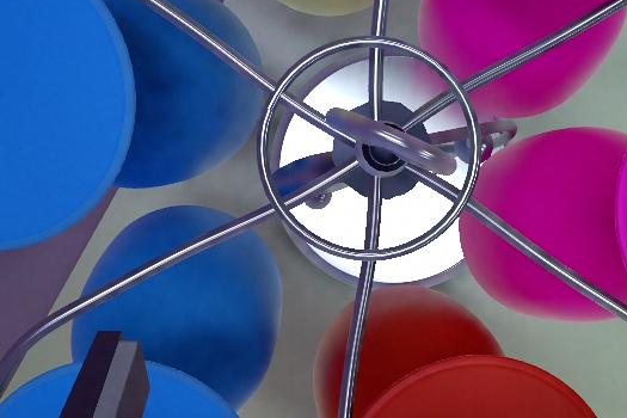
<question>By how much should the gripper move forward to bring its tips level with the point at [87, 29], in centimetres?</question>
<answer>Approximately 9.4 centimetres</answer>
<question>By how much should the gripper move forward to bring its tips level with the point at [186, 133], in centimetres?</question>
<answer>Approximately 16.0 centimetres</answer>
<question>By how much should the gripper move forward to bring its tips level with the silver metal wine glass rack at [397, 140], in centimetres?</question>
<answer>Approximately 5.2 centimetres</answer>
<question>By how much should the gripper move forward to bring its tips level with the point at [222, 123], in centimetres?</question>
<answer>Approximately 17.8 centimetres</answer>
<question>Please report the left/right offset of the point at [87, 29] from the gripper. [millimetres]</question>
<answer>Left: 71 millimetres</answer>
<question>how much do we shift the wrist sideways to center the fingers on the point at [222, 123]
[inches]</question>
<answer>Left: 2.4 inches</answer>
